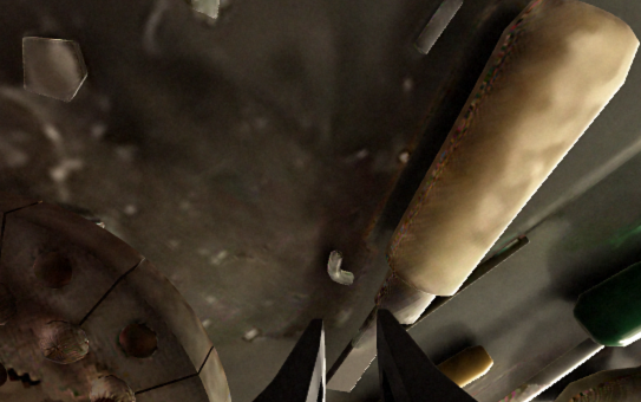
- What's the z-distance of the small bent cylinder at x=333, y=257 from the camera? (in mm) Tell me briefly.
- It's about 134 mm away.
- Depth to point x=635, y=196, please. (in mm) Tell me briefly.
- Estimated at 153 mm.
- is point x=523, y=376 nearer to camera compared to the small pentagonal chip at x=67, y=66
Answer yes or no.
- no
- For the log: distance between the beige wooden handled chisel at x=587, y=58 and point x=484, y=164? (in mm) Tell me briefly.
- Around 31 mm.
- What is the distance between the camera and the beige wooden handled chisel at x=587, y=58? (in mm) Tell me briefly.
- I'd estimate 87 mm.
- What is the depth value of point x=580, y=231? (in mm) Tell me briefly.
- That's 157 mm.
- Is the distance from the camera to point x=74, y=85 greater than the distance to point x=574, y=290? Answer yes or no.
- no
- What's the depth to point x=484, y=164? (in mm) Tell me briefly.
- Looks like 101 mm.
